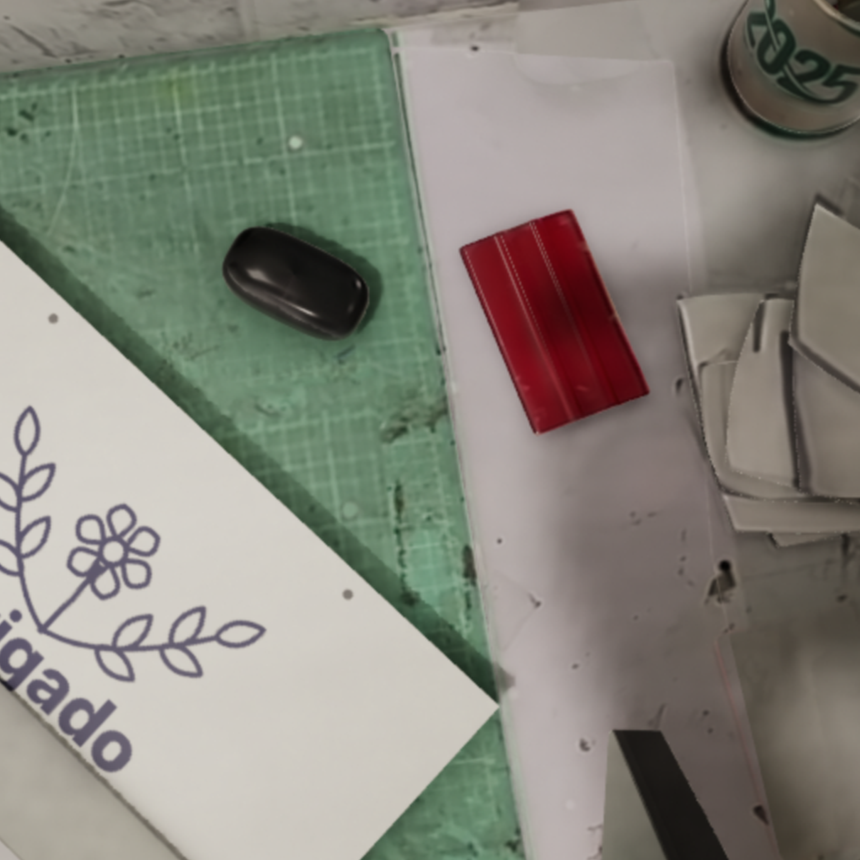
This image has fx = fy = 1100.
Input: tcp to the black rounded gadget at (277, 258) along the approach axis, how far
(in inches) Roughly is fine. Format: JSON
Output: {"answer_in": 15}
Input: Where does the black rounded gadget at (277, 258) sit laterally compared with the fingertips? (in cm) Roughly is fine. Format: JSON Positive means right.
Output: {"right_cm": -5}
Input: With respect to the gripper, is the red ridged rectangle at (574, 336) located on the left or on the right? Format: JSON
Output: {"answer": "right"}
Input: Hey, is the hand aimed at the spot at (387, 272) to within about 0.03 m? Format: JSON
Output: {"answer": false}
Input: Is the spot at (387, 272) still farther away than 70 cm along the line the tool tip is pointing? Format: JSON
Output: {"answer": false}
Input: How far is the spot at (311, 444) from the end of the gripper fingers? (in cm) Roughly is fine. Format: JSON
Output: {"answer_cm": 38}
